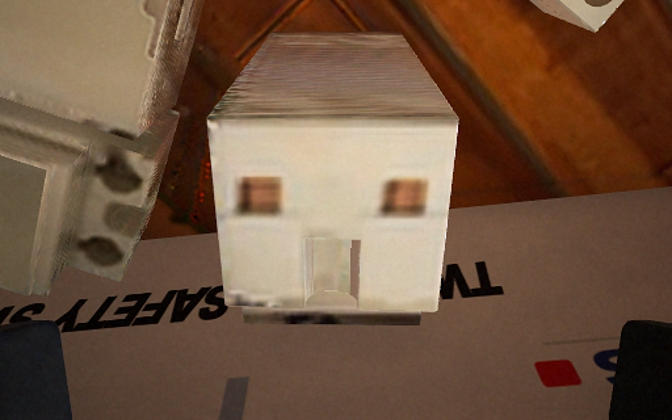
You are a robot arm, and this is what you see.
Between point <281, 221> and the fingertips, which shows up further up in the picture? point <281, 221>
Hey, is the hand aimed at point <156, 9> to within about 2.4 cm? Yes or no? no
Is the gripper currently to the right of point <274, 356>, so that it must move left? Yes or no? yes
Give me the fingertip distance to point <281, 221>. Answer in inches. approx. 1.2 in
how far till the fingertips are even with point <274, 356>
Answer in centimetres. approx. 4.9 cm
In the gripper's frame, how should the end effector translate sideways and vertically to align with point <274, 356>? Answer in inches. left by 0.5 in, down by 1.1 in
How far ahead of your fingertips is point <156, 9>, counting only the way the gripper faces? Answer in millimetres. approx. 67 mm
